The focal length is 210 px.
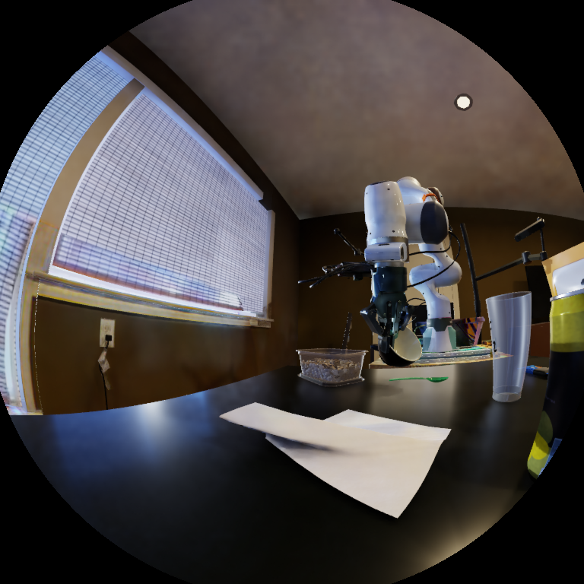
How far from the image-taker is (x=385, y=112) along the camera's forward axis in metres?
1.10

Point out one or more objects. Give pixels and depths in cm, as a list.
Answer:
- clear container [312, 359]: 53.1 cm
- white napkin [391, 456]: 13.7 cm
- bowl [407, 350]: 44.7 cm
- tall translucent cup [507, 378]: 18.7 cm

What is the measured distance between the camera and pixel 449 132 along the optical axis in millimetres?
1082

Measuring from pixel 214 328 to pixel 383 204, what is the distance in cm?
117.8

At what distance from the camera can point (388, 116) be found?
1128 mm

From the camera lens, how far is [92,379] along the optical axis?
0.51 metres

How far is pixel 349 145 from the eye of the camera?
1516 mm

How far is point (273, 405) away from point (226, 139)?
1.81 meters

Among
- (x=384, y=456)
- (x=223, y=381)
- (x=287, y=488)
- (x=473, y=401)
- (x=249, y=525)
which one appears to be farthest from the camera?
(x=223, y=381)

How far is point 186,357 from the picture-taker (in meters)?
1.02

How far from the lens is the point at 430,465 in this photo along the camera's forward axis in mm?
114

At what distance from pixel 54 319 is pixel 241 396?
73.7cm

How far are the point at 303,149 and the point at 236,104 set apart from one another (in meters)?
0.73

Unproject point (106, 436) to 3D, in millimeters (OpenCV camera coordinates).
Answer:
(-197, 154, 125)

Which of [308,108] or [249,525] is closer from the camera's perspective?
[249,525]

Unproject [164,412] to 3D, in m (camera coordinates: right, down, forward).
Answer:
(-0.185, 0.175, 0.235)

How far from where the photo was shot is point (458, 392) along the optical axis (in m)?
0.29
